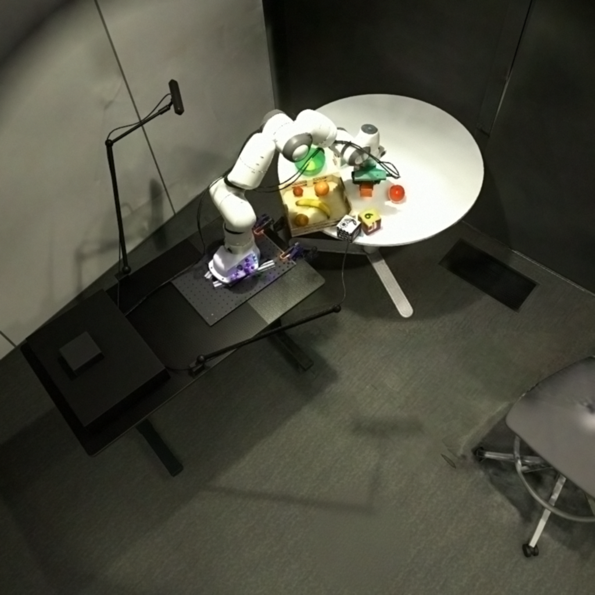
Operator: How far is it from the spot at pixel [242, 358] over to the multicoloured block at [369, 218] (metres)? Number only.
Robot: 1.09
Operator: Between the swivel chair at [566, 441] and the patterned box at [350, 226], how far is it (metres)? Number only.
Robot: 1.22
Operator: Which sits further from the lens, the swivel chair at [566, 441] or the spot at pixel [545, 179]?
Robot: spot at pixel [545, 179]
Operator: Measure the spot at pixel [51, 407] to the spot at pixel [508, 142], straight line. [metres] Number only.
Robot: 2.71
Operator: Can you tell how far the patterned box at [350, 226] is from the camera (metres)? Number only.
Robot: 2.54
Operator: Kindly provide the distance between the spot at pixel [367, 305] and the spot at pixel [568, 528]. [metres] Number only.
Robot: 1.46
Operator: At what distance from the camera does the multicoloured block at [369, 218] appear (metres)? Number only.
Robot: 2.55
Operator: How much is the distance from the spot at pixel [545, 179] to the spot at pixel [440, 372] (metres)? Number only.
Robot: 1.11
